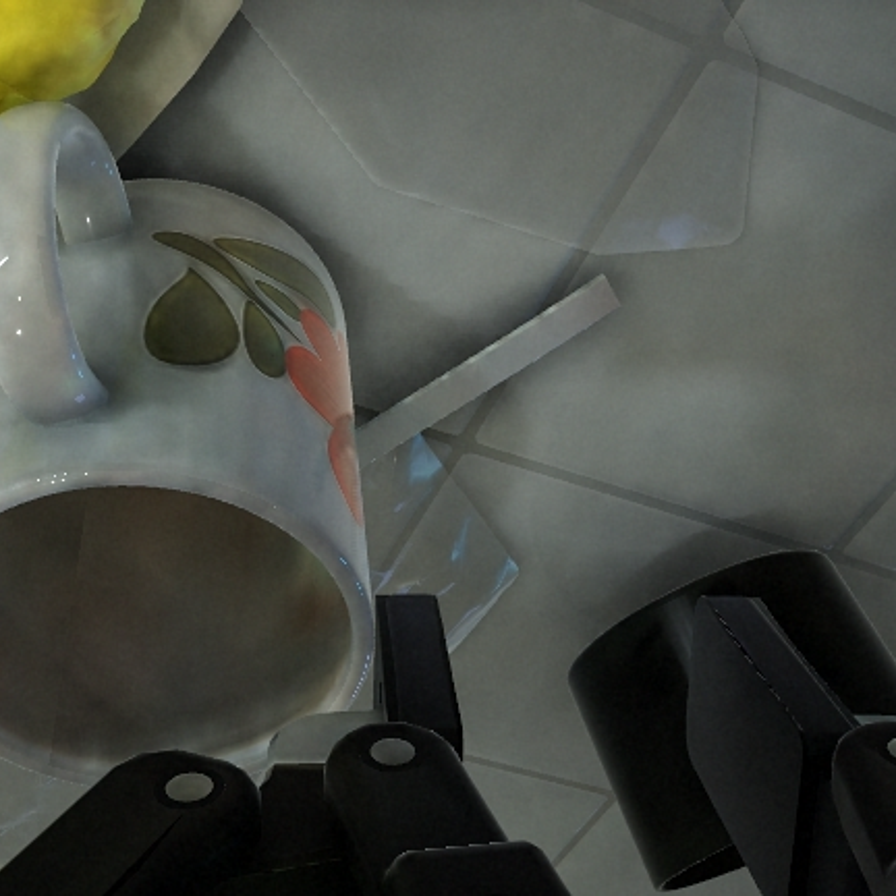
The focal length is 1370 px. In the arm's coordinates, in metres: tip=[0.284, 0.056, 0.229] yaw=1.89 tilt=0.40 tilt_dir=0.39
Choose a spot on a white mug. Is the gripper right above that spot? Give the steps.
White mug: at (206, 430)
Going straight down, the gripper lands at: (435, 133)
Error right in the image ≈ -0.045 m
Error up in the image ≈ -0.012 m
Image right, in the arm's axes = (cos(yaw), sin(yaw)) = (cos(1.89), sin(1.89)) = (-0.314, 0.949)
Image up, in the arm's axes = (-sin(yaw), cos(yaw)) = (-0.949, -0.314)
Move = error right · image right + error up · image up = -0.045 · (-0.314, 0.949) + (-0.012) · (-0.949, -0.314) = (0.026, -0.039) m
New position = tip + move = (0.284, 0.056) + (0.026, -0.039) = (0.310, 0.017) m
Distance to move = √(0.026² + (-0.039)²) = 0.047 m
Lined up (within 0.02 m)? 0.047 ≥ 0.02, so no
